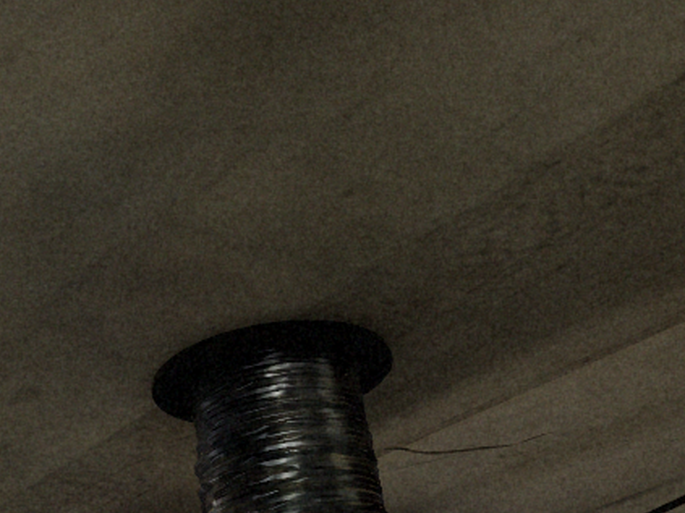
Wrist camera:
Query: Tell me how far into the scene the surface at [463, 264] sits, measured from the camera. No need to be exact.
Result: 6 inches
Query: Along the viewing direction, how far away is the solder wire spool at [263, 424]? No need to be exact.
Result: 6 inches
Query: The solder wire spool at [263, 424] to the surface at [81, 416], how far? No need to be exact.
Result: 2 inches
